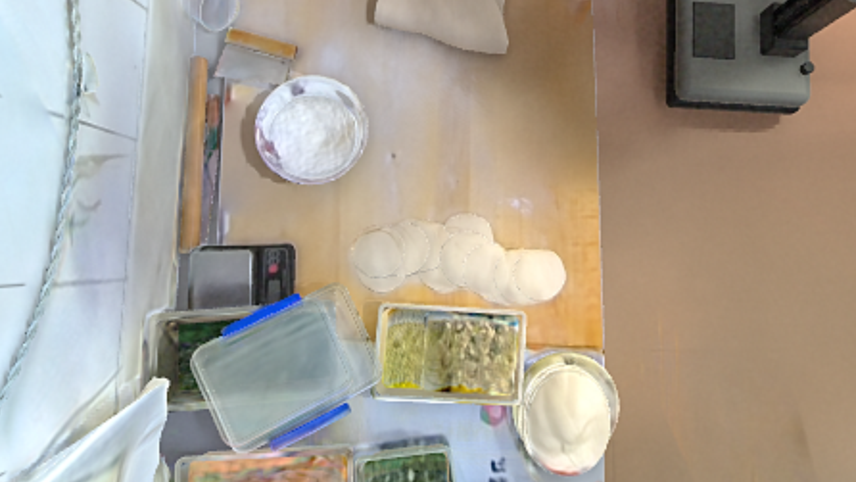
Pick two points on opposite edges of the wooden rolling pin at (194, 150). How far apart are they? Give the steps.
True span: about 42.0 cm
Endpoints: (189, 253), (200, 57)
Apparent span = sqrt((200 - 189)^2 + (253 - 57)^2) = 196 px
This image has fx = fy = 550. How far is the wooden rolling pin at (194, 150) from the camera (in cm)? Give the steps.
Distance = focal length * true span / apparent span = 550 * 42.0 / 196 = 117.9 cm
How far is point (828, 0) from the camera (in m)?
1.569
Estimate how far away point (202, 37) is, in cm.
123.1
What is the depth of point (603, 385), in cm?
114.8
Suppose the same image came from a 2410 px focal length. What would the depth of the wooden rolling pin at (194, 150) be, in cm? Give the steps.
Distance = focal length * true span / apparent span = 2410 * 42.0 / 196 = 516.4 cm
